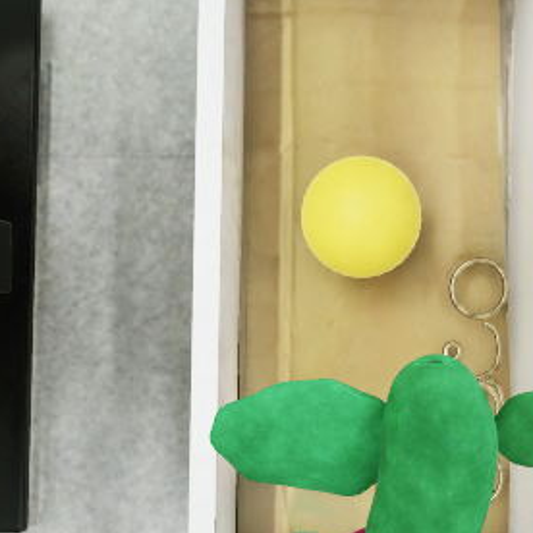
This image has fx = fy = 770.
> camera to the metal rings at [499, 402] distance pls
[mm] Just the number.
426
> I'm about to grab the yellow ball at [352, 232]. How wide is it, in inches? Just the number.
2.3
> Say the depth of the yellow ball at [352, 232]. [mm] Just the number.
365
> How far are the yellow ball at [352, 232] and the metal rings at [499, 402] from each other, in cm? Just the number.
13.2
